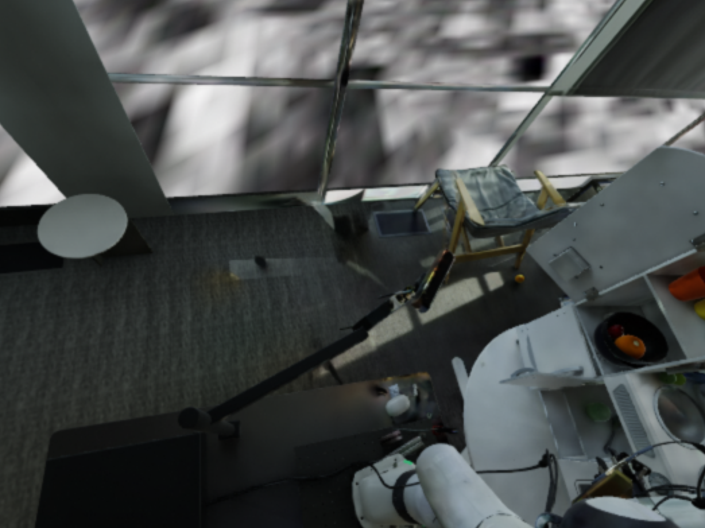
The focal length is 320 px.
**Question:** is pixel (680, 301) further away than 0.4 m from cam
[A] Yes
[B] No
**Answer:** A

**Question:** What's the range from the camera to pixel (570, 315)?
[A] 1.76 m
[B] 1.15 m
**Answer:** B

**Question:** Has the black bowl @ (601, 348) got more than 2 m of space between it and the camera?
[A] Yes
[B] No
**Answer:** B

